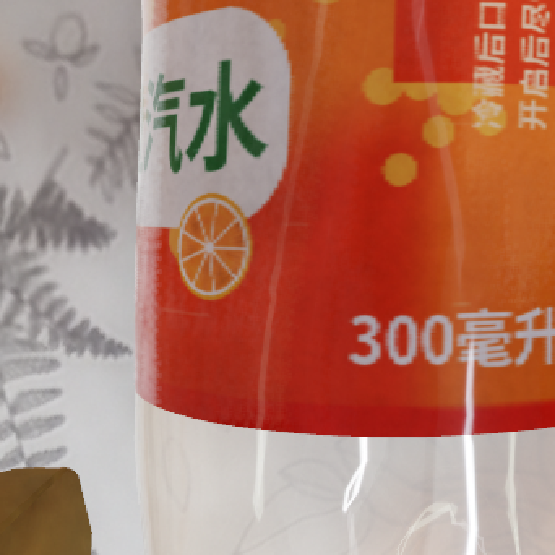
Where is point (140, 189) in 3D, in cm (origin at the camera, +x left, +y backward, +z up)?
(1.3, -8.5, 0.9)

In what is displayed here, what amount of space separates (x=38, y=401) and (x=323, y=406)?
0.097 metres

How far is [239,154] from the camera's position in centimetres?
7.1

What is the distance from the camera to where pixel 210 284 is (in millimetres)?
74

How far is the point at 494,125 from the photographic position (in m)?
0.066

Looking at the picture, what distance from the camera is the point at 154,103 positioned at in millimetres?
81

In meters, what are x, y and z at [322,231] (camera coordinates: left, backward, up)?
(-0.004, -0.068, 0.004)

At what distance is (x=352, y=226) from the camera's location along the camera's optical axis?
0.221 feet

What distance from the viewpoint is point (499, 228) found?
0.219ft

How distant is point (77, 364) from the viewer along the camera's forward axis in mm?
150

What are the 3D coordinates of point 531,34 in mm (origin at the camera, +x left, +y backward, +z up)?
(-20, -66, 19)

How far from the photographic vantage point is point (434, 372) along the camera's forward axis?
0.221ft

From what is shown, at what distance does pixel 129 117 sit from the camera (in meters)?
0.140

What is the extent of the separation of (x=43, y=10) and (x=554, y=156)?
0.335ft
